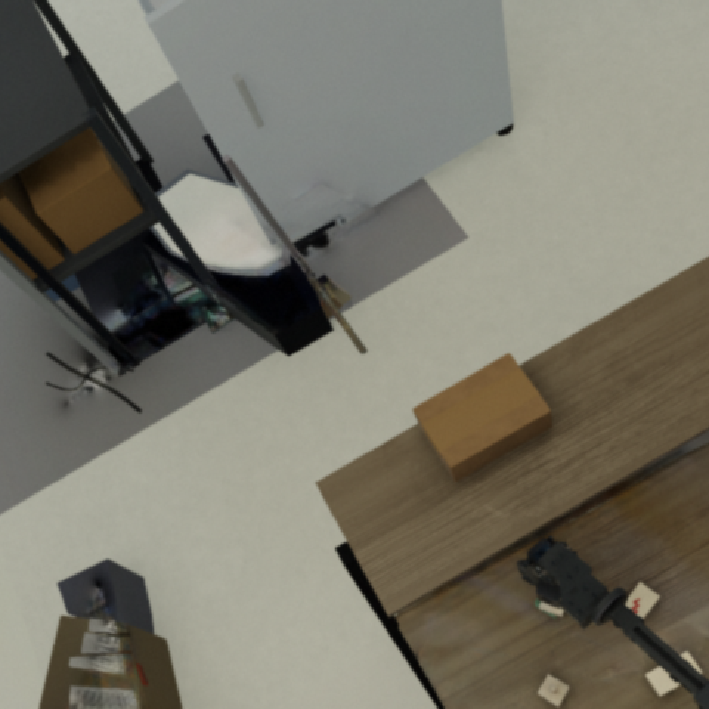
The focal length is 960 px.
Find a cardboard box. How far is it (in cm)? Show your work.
Location: (483, 430)
Opposite edges: (432, 446), (534, 387)
Apparent size = √((534 − 432)² + (446 − 387)²) = 118 px
Real size ≈ 15.1 cm
Depth = focal length × real size / apparent size = 960 × 15.1 / 118 = 122.8 cm
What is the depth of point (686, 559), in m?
1.28
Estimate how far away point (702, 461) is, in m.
1.32
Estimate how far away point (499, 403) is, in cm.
124.6
